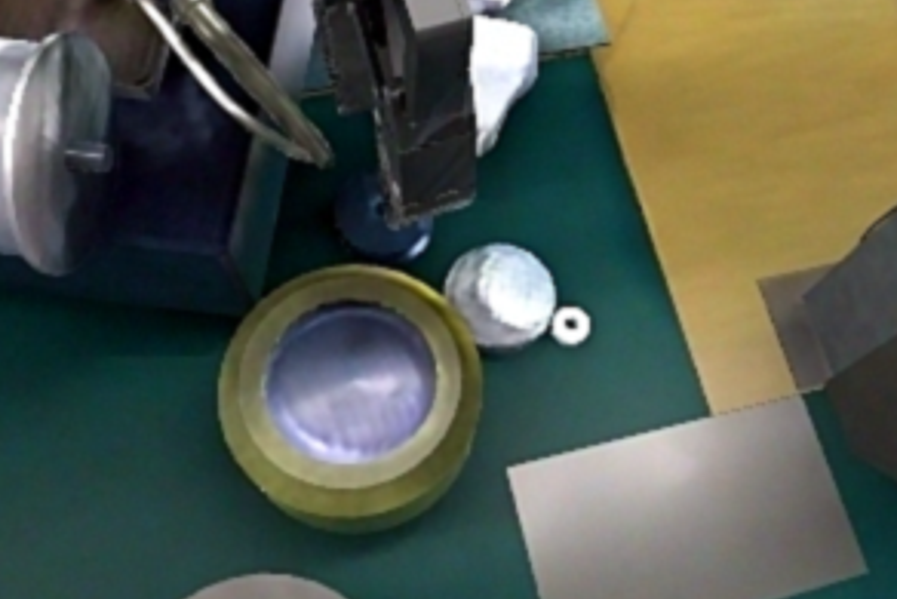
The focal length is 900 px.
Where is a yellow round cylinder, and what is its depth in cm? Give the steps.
Position in the image: (354, 496)
Opposite edges: (261, 302), (448, 489)
Size in pixels = sqrt((448 - 261)^2 + (489 - 302)^2) = 264 px
Real size ≈ 9.3 cm
Depth = focal length * real size / size in pixels = 900 * 9.3 / 264 = 31.7 cm
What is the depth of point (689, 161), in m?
0.417
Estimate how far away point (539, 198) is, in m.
0.403
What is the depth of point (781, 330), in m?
0.388
